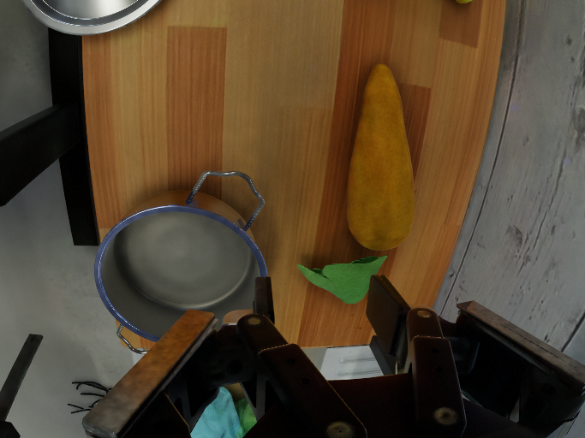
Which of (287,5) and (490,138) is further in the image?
(490,138)

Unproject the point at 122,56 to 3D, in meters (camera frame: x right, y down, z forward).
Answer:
(-0.086, -0.085, 0.165)

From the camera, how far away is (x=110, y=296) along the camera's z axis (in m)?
0.196

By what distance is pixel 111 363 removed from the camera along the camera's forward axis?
3.294 feet

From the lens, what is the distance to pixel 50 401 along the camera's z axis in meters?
1.061

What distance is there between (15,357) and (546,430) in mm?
1377

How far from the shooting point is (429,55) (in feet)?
0.632

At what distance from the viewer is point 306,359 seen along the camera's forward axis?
0.094 m

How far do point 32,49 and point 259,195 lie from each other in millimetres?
744

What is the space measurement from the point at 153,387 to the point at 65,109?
2.205 feet

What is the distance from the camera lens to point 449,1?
179mm

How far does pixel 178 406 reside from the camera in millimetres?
94

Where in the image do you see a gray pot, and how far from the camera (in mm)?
[199, 251], 224 mm

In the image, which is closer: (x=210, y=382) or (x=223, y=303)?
(x=210, y=382)

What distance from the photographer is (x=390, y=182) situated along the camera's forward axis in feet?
0.625

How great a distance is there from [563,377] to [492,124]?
17.8 cm

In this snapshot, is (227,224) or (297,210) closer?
(227,224)

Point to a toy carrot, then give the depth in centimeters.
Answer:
(371,168), 19.0 centimeters

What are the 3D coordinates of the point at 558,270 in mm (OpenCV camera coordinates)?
(145, 26, 165)
